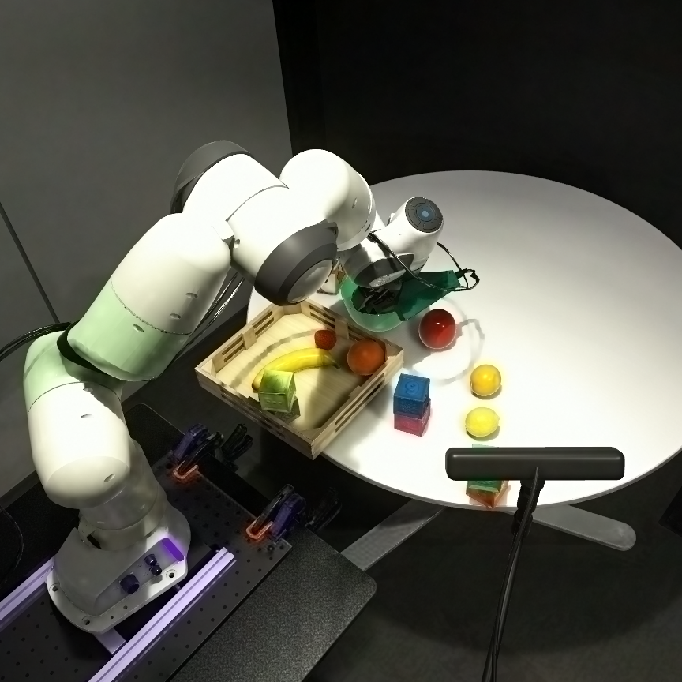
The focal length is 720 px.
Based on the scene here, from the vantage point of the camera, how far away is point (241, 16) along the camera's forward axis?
2.045 m

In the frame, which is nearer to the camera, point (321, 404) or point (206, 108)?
point (321, 404)

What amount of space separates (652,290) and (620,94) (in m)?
0.517

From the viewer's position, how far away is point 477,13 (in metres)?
1.868

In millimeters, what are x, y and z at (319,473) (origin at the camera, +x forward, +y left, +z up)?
(2154, 65, -398)

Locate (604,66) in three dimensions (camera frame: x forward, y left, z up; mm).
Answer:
(1722, -630, 656)

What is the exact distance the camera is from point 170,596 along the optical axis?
1111 millimetres

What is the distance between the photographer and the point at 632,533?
6.383 feet

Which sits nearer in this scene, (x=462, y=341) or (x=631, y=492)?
(x=462, y=341)

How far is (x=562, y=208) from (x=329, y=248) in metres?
1.130

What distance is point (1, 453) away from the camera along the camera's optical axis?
2056 mm

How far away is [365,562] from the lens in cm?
193.2

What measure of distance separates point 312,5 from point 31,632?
1937 millimetres

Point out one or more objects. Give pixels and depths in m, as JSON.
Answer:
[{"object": "green toy block", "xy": [277, 382], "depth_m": 1.289}, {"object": "yellow fruit", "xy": [474, 420], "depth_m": 1.286}, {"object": "big red apple", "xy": [442, 324], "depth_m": 1.424}, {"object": "orange", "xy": [364, 353], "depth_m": 1.382}, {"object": "blue block", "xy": [414, 395], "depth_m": 1.261}]

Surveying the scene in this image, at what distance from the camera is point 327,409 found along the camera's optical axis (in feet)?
4.512

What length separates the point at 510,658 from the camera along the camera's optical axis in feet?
5.770

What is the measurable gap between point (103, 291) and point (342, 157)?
75.07 inches

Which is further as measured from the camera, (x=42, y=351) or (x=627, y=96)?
(x=627, y=96)
